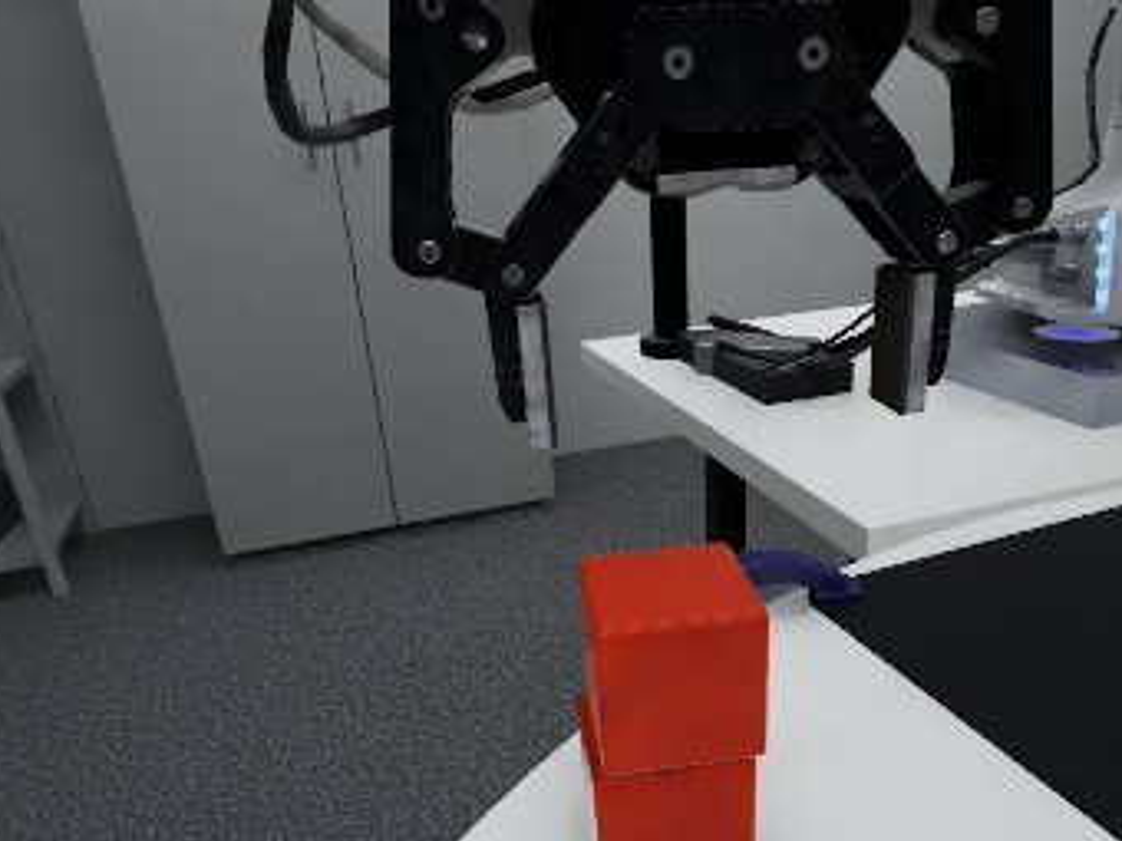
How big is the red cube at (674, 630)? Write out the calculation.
True span ≈ 6.6 cm
Endpoints: (666, 547), (689, 764)
Span in the image = √((689 - 666)² + (764 - 547)²) = 218 px
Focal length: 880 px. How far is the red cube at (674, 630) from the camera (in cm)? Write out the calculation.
Distance = focal length · true span / span in the image = 880 · 6.6 / 218 = 26.6 cm
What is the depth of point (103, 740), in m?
1.661
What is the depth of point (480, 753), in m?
1.560
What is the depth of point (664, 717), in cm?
24.8
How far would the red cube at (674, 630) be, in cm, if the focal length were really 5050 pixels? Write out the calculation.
Distance = focal length · true span / span in the image = 5050 · 6.6 / 218 = 152.9 cm
